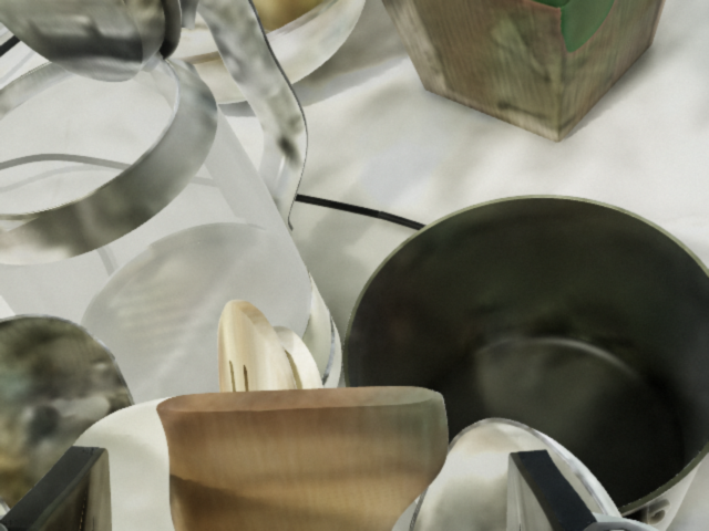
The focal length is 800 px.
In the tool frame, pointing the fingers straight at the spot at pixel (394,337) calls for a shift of 30mm to the right and 28mm down.
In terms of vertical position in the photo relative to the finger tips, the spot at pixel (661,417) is further up.
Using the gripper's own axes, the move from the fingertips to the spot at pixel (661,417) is 175mm to the right, 73mm down and 252mm forward.
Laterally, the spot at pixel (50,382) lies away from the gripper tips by 96mm to the left.
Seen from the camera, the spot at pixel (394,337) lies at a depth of 422mm.
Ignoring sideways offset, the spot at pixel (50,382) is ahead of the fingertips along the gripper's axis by 103mm.
